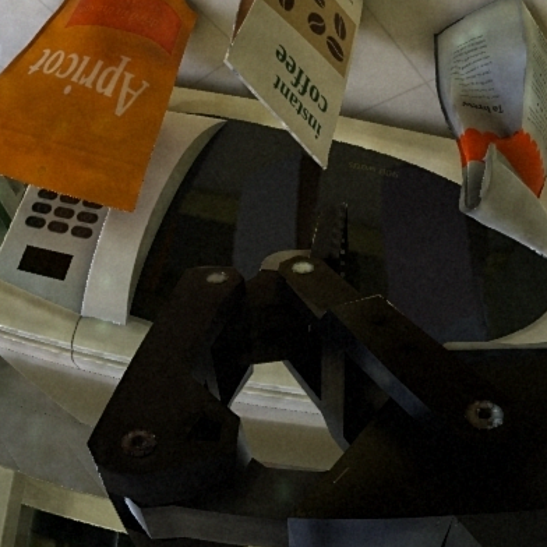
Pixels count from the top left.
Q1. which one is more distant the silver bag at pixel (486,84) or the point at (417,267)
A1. point at (417,267)

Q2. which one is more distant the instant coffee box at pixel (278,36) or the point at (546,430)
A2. instant coffee box at pixel (278,36)

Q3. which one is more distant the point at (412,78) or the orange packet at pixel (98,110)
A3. point at (412,78)

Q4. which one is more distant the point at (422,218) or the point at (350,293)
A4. point at (422,218)

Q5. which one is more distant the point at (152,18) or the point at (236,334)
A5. point at (152,18)

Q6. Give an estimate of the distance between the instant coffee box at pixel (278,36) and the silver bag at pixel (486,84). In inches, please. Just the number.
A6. 6

